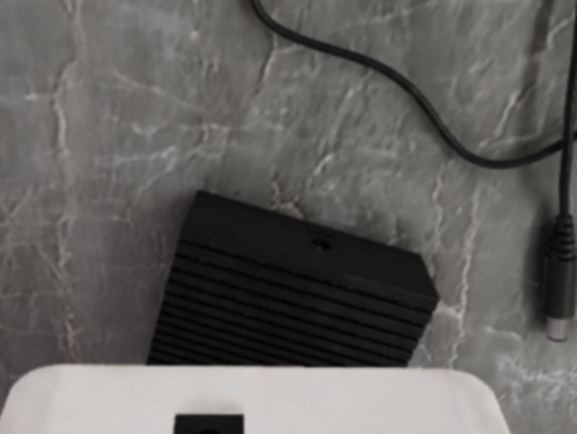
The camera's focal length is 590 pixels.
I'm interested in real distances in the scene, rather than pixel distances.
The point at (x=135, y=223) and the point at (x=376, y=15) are 0.088 m apart.
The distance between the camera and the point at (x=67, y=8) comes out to 0.151 m.
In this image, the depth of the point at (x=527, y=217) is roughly 0.172 m.
